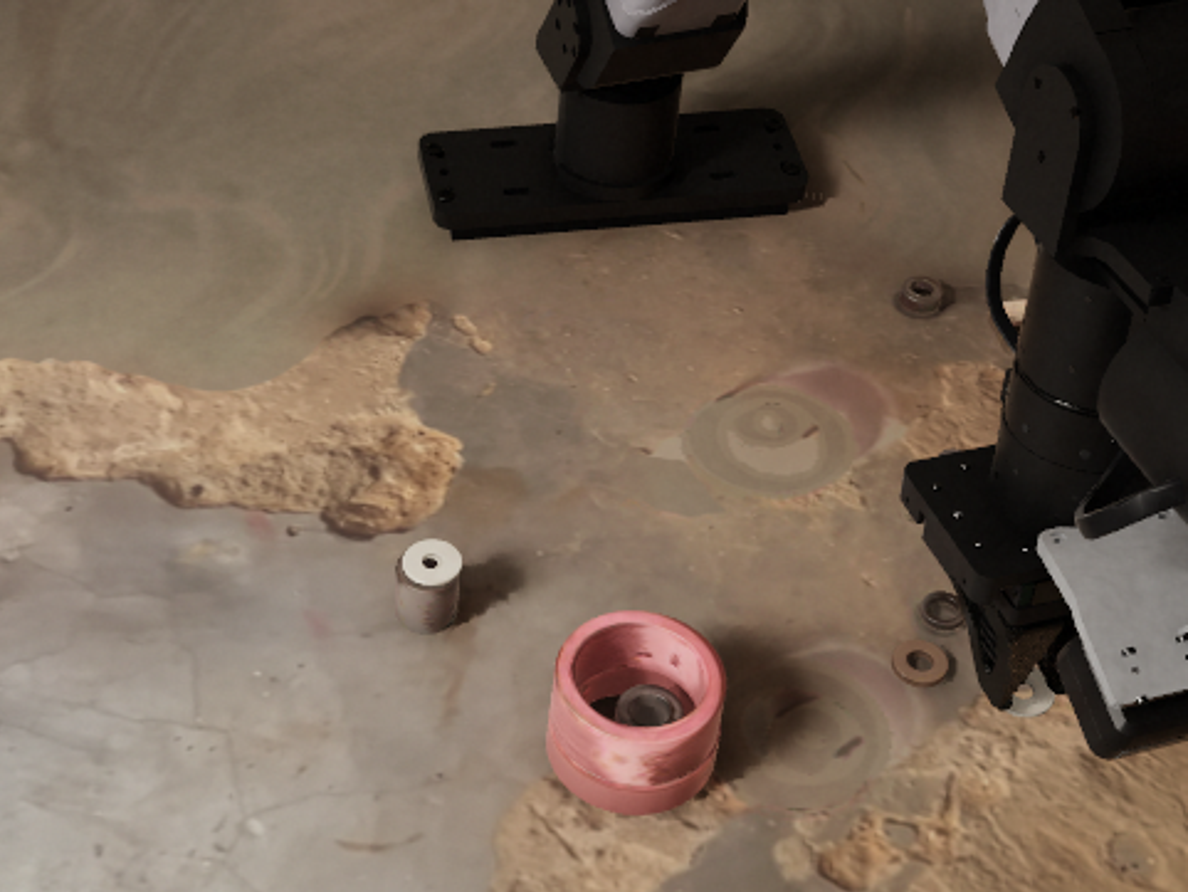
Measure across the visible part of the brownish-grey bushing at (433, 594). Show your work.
Actual size ≈ 2.8 cm
Edge pixels: (395, 594), (459, 594)
Apparent size = 459 − 395 = 64 px
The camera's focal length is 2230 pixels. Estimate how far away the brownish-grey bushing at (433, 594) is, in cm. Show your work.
Depth = focal length × actual size ÷ apparent size = 2230 × 2.8 ÷ 64 = 97.6 cm
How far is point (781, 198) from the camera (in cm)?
116.8
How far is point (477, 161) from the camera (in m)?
1.174
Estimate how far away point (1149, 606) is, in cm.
73.8
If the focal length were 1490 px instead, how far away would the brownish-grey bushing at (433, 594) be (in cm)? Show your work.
Depth = focal length × actual size ÷ apparent size = 1490 × 2.8 ÷ 64 = 65.2 cm
